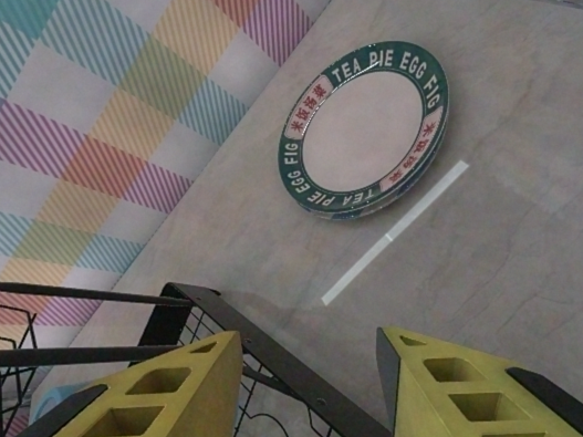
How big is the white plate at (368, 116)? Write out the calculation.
Actual size ~ 19.7 cm
Edges: (292, 197), (434, 56)
Apparent size = sqrt((434 - 292)**2 + (197 - 56)**2) = 200 px
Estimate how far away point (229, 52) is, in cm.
45.5
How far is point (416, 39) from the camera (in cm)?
33.4
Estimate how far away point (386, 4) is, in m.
0.38
